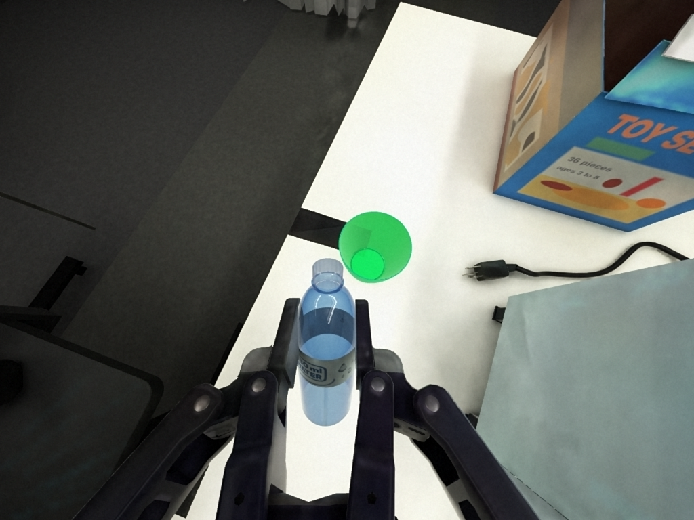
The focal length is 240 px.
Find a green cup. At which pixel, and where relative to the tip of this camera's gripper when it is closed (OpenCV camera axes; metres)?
[379, 254], offset (0.055, -0.033, 0.198)

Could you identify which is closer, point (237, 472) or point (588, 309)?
point (237, 472)

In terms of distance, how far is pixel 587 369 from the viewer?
0.164m

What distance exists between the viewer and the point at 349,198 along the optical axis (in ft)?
1.162

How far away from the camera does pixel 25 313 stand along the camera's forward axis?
0.299 metres

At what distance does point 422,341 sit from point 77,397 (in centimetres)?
38.8

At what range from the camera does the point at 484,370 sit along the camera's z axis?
28.8 cm

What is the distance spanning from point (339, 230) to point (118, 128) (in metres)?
1.778

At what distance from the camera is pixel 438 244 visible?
335mm

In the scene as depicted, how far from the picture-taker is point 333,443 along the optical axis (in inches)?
10.36

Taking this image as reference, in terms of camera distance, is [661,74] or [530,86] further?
[530,86]

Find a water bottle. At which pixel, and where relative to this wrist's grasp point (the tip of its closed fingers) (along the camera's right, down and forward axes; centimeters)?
(335, 379), offset (0.5, 3.7, -0.3)

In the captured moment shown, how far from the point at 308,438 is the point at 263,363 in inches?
9.04

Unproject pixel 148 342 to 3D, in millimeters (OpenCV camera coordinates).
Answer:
(-854, 355, 1015)

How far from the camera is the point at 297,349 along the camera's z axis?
0.117 metres

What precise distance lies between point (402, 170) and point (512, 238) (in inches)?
7.45

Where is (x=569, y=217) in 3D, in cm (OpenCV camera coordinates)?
(33.3, -6.4, 35.2)

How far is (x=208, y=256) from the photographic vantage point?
3.712 feet

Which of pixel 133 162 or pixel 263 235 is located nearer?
pixel 263 235
